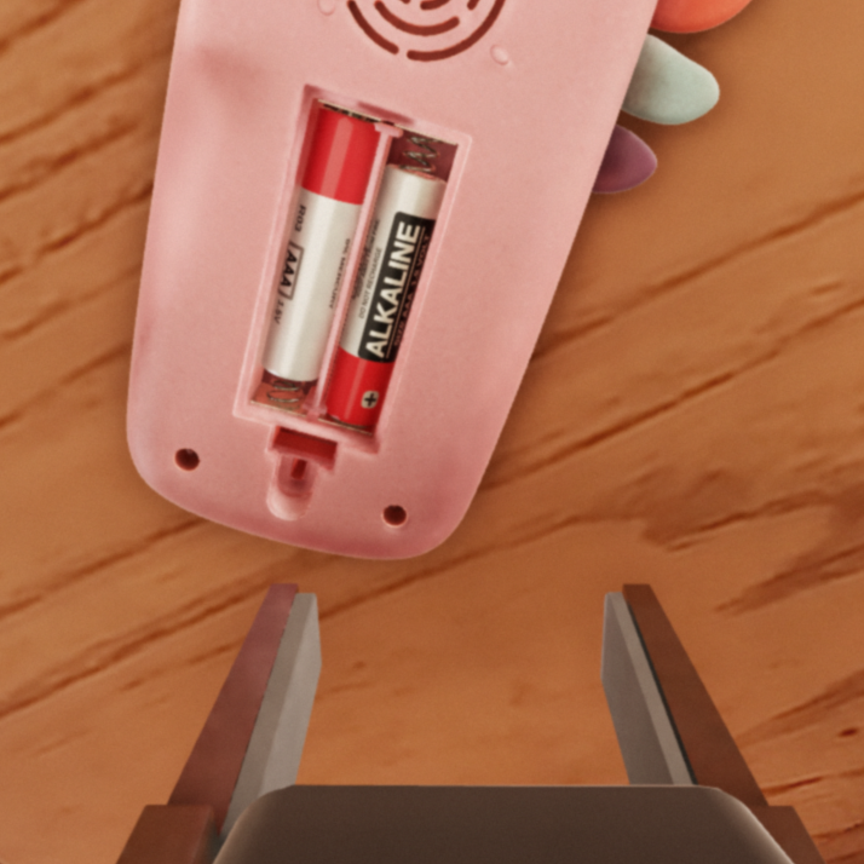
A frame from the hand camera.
Is the spot at pixel 756,10 to the gripper's left or to its right?
=> right
Up or down in the image to point at the spot at pixel 756,10?
=> up
Tell me how much farther the gripper must advance to line up with the spot at pixel 756,10. Report lengths in metres.
=> 0.045
